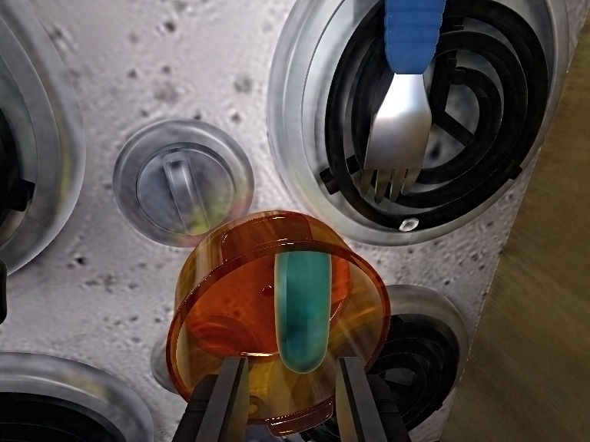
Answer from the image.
Tell me whether the stove knob at pixel (x=179, y=192) sits left of the fingers.
(1) Yes
(2) No
Answer: 1
Say whether the arm needs to shift left or right to align with the blue handled utensil at pixel (x=409, y=122).
(1) left
(2) right
Answer: 2
Sighting down the gripper, is pixel (x=164, y=245) within 3cm of that line?
(1) Yes
(2) No
Answer: 2
Tell the distance of the fingers tips to pixel (x=495, y=349).
(1) 3.7cm
(2) 8.0cm
(3) 17.5cm
(4) 38.2cm
Answer: 3
What vertical correction in the tool frame aligns the tool tip with the blue handled utensil at pixel (x=409, y=122)?
(1) 8.3cm up
(2) 8.3cm down
Answer: 1
how far ahead along the gripper direction is the stove knob at pixel (x=179, y=192)
(1) 1.9cm
(2) 1.3cm
(3) 0.8cm
(4) 2.9cm
Answer: 4
Looking at this frame, how far are the fingertips from pixel (x=436, y=361)?
(1) 13.8cm
(2) 19.8cm
(3) 28.4cm
Answer: 1
Measured only along the gripper's pointing direction, how far away from the fingertips is the blue handled utensil at pixel (x=409, y=122)?
(1) 2.0cm
(2) 3.9cm
Answer: 2
